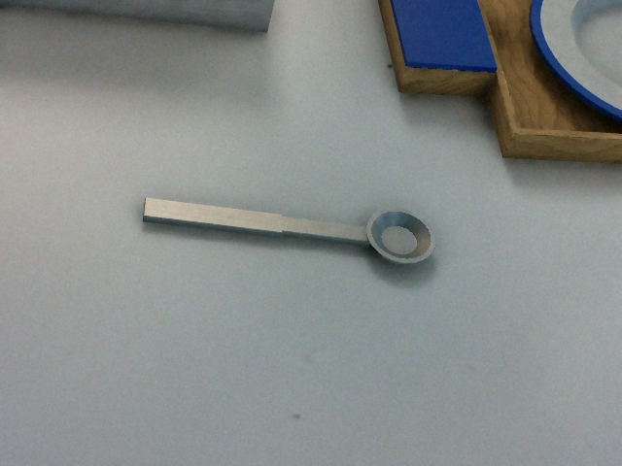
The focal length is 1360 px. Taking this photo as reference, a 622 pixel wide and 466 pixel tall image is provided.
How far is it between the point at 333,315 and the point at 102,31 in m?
0.177

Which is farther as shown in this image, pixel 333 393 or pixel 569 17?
pixel 569 17

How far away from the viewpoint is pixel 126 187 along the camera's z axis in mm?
551

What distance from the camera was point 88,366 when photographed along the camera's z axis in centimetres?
49.3

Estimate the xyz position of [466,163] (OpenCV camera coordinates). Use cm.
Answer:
(6.8, -3.1, 60.0)

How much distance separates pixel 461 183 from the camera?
59.1 centimetres

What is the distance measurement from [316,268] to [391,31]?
0.480ft

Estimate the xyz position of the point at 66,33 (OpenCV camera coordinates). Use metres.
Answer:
(-0.108, -0.089, 0.602)

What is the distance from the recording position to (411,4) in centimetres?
63.2

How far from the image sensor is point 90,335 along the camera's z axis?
501 mm

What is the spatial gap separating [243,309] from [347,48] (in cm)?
16.6

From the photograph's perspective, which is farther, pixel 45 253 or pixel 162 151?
pixel 162 151

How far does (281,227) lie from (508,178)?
11.4cm

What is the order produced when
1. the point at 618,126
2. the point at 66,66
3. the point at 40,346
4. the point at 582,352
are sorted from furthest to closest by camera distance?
the point at 618,126, the point at 66,66, the point at 582,352, the point at 40,346

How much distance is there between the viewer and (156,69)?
599mm

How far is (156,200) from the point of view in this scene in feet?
1.785

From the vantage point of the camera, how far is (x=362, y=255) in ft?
1.814
